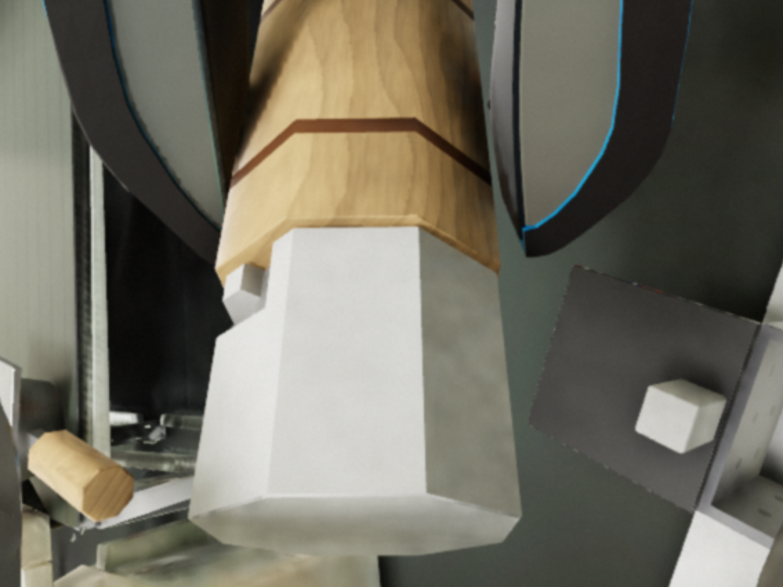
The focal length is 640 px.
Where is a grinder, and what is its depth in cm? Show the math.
Location: (358, 20)
Opposite edges: (241, 120), (481, 93)
Size in the image = √((481 - 241)² + (120 - 93)²) = 242 px
Actual size ≈ 4.3 cm
Depth = focal length · actual size / size in the image = 640 · 4.3 / 242 = 11.4 cm
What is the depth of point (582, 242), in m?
0.275
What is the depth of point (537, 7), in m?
0.086
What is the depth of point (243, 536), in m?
0.089
